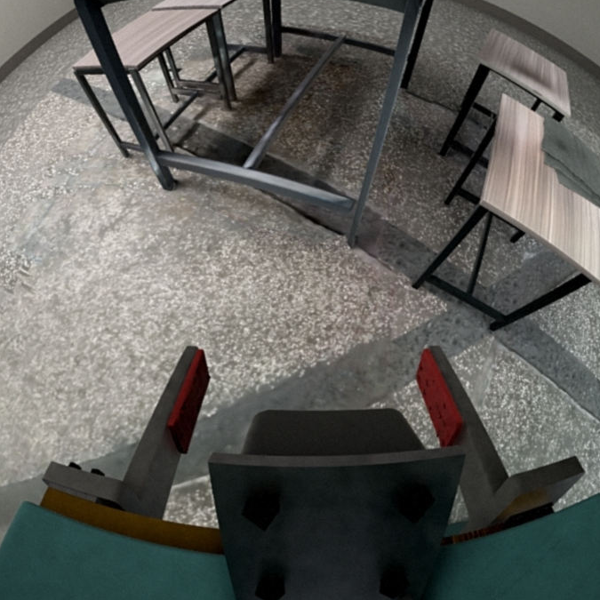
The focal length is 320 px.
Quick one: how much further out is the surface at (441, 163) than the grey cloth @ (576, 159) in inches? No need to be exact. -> 21
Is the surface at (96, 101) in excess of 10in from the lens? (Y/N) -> Y
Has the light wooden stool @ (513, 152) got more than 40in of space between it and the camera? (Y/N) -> N
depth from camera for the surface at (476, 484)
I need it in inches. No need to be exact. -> 3
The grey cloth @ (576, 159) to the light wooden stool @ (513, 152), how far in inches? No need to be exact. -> 8
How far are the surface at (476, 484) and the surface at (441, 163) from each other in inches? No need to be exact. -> 46
